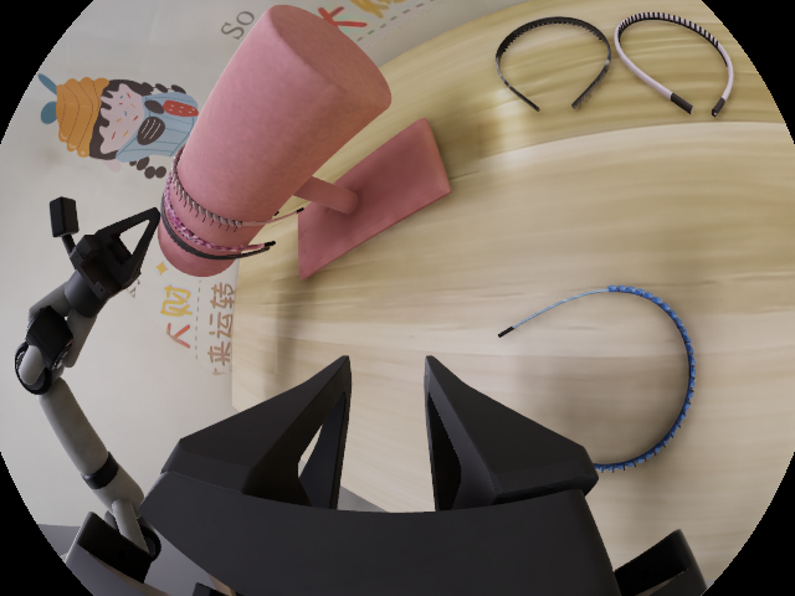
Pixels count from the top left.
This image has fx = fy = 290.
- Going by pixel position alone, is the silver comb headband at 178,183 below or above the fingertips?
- above
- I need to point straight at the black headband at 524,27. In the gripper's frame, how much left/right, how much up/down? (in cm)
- right: 14.4 centimetres and up: 25.9 centimetres
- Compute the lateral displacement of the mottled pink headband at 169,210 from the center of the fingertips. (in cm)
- left: 20.3 centimetres
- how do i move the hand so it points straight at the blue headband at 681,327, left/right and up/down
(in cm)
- right: 18.3 centimetres and up: 0.5 centimetres
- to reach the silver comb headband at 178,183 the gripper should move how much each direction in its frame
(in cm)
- left: 17.8 centimetres, up: 8.3 centimetres and forward: 11.4 centimetres
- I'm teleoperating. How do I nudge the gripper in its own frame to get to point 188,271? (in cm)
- left: 23.0 centimetres, down: 1.2 centimetres and forward: 16.6 centimetres
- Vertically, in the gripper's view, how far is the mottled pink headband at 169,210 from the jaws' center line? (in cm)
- up: 6.1 centimetres
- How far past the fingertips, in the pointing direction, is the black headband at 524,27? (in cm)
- about 21.7 centimetres
